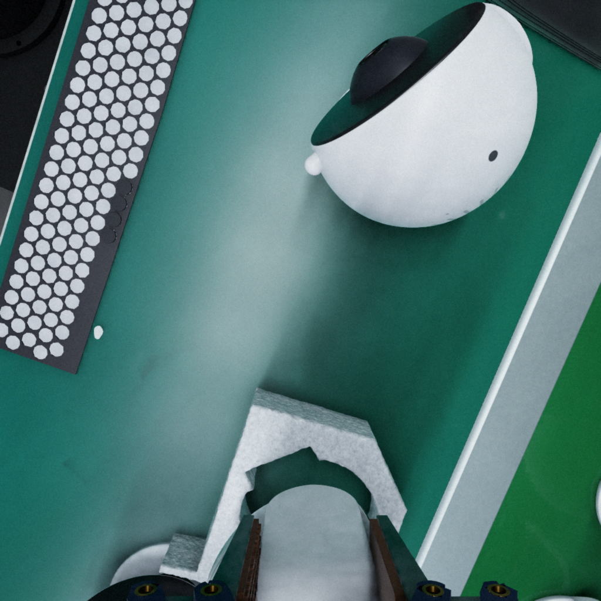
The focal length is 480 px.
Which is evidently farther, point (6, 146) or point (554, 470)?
point (6, 146)

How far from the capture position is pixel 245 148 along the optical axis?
0.31m

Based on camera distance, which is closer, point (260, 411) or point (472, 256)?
point (260, 411)

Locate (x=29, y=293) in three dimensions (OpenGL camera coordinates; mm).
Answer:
(-182, 5, -321)

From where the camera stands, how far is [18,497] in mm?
338

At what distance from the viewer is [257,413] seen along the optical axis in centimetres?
29.6

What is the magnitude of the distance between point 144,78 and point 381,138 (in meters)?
0.18

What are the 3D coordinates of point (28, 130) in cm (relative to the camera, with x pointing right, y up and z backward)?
(-36.3, 22.7, -64.0)

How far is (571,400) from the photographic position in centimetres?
34.1

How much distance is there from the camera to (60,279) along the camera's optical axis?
1.048 ft

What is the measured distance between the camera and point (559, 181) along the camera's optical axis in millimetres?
320

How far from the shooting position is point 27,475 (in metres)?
0.34

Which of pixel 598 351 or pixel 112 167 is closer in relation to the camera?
pixel 112 167

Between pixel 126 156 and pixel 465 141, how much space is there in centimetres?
21.6

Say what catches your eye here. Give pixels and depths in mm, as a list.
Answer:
- hexagonal block ring (302,422): 298 mm

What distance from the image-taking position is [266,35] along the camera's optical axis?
0.31 metres

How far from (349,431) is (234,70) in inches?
9.54

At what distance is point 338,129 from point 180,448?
23.8 centimetres
